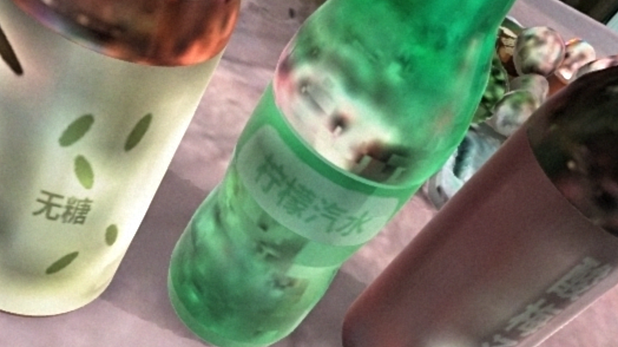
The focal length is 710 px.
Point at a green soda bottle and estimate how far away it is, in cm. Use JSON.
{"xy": [352, 107], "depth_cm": 20.2}
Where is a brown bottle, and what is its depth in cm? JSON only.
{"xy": [457, 298], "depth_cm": 26.6}
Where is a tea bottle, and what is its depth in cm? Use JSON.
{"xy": [97, 37], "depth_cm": 17.0}
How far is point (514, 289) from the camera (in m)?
0.252
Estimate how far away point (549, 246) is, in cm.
23.8
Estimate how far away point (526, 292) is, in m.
0.251
